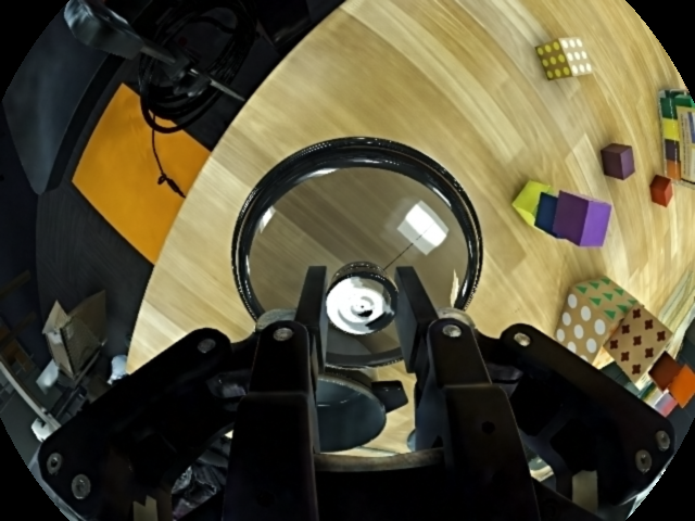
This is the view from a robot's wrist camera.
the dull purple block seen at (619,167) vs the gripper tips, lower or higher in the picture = Higher
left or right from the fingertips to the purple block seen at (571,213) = Right
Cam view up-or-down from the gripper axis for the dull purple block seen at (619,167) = Up
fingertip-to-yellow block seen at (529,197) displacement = 12.5 centimeters right, 3.1 centimeters up, 6.7 centimeters forward
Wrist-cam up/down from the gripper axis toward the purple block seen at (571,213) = Up
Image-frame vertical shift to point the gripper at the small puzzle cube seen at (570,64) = Up
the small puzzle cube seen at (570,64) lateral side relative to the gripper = Right
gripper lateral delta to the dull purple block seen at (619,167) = 23.0 centimeters right
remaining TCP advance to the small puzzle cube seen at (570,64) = 5.1 centimeters
